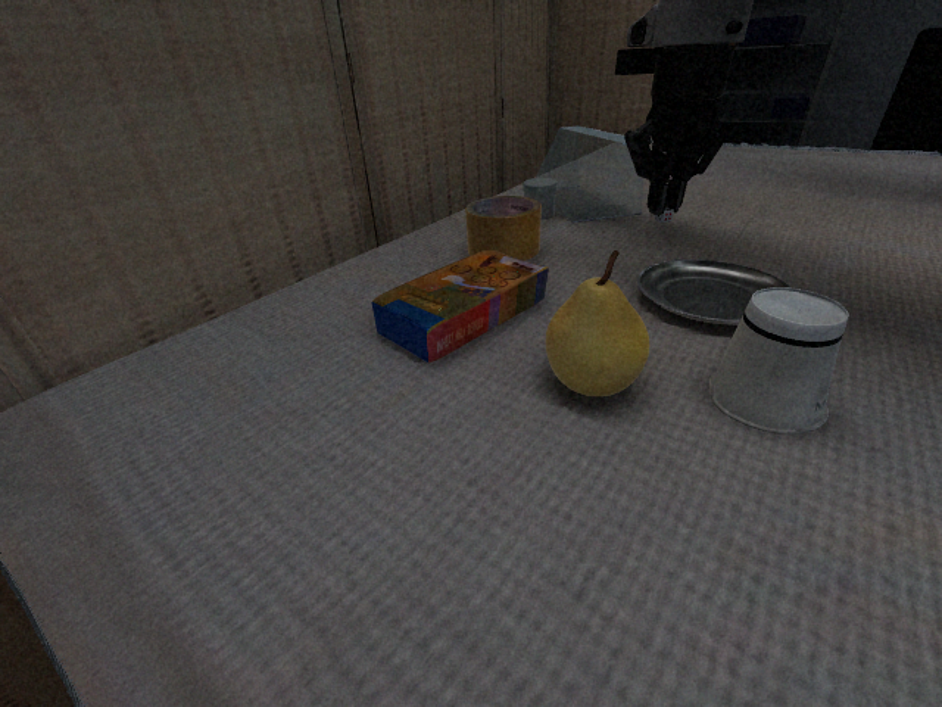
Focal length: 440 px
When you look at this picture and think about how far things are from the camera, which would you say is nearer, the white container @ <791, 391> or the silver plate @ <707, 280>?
the white container
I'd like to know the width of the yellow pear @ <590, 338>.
6.5 centimetres
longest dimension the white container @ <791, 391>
9.5 centimetres
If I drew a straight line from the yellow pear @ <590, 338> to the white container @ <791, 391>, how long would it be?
12.5 centimetres
